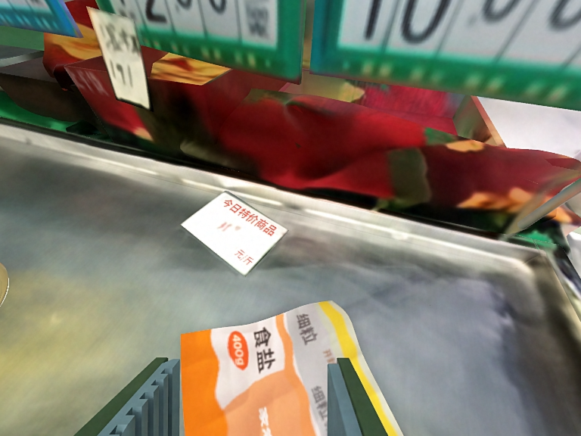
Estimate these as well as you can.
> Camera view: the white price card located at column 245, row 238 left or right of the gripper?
Left.
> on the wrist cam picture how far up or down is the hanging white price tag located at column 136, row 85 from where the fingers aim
Up by 20.9 centimetres.
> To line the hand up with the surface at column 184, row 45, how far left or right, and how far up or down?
Left by 9.4 centimetres; up by 22.4 centimetres.
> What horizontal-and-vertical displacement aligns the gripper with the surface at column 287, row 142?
Right by 0.7 centimetres; up by 17.2 centimetres.
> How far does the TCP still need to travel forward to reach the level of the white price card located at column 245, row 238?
~25.3 centimetres.
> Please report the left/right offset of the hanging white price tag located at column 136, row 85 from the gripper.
Left by 16.9 centimetres.
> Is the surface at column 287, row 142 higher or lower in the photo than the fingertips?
Higher.
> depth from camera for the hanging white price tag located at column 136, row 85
~25.6 centimetres.
